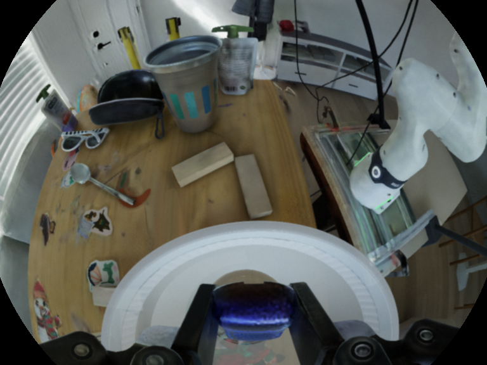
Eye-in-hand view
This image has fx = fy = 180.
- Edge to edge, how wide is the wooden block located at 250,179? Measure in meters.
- Around 0.026 meters, I'd say.
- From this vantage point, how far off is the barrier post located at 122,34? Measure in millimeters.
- That's 772 millimeters.
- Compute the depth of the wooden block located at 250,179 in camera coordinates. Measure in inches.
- Around 8.1 inches.
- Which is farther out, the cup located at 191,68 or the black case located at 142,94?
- The more distant is the black case.
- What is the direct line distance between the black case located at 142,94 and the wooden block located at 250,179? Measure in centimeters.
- About 27.2 centimeters apart.
